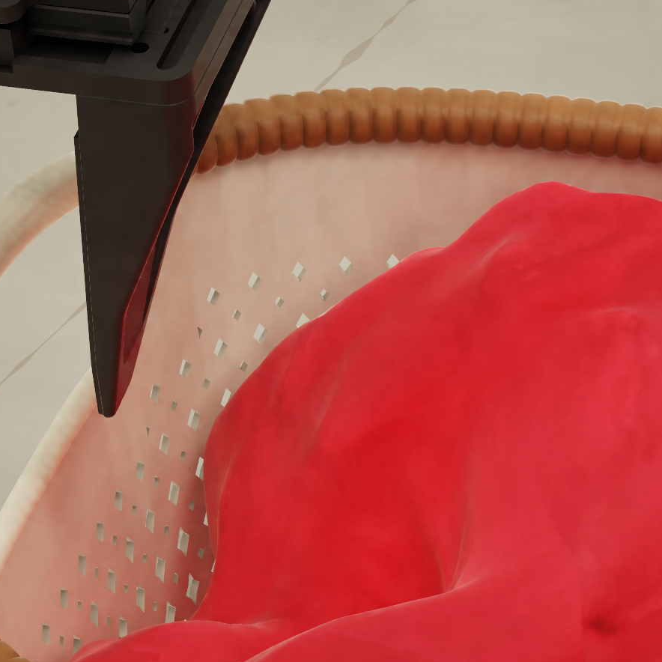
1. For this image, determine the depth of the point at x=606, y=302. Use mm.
430 millimeters
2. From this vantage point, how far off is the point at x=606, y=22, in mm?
864 millimeters
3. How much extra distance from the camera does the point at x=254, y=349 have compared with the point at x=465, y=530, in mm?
106 millimeters
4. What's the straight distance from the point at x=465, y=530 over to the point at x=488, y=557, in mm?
20 millimeters
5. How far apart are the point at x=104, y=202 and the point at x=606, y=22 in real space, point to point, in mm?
485 millimeters
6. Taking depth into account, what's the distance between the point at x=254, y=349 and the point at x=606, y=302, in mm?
133 millimeters
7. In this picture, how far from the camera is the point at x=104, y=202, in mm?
411 millimeters
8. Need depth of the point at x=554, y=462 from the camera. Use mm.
413 millimeters
